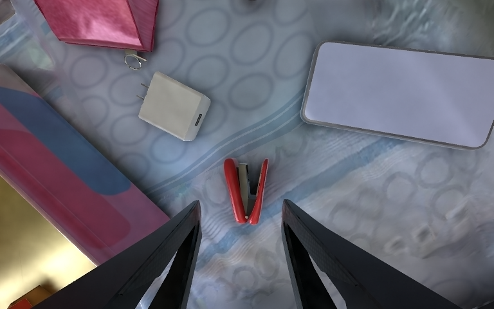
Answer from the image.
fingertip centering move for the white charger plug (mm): 59 left / 50 up
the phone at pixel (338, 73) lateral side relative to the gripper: right
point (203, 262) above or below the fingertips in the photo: below
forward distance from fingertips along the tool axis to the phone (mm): 79
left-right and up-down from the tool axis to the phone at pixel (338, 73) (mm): 91 right / 83 up
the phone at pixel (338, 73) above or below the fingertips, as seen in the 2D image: above
